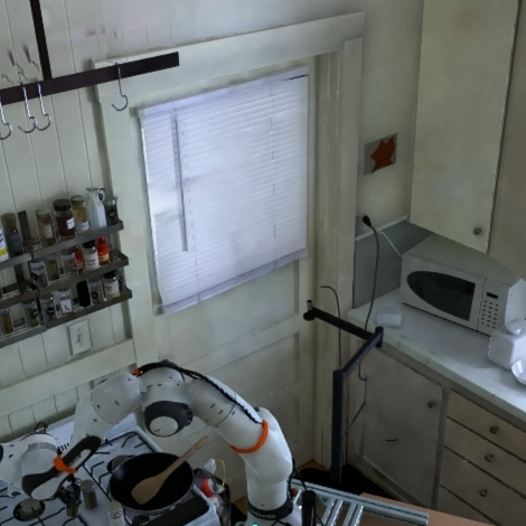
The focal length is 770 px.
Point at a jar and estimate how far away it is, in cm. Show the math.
Pixel: (80, 212)
Edges: (76, 194), (83, 234)
Apparent span = sqrt((83 - 76)^2 + (234 - 194)^2) = 41 px
True span: about 12.3 cm
Depth = focal length * true span / apparent span = 770 * 12.3 / 41 = 231.0 cm
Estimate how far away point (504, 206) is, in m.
2.850
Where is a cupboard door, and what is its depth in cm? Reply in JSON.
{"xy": [402, 401], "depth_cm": 327.6}
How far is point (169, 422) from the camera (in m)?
1.893
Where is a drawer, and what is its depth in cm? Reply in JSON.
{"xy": [517, 442], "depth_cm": 282.2}
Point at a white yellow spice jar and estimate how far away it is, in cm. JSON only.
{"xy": [0, 254], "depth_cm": 222.8}
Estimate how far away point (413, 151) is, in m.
3.139
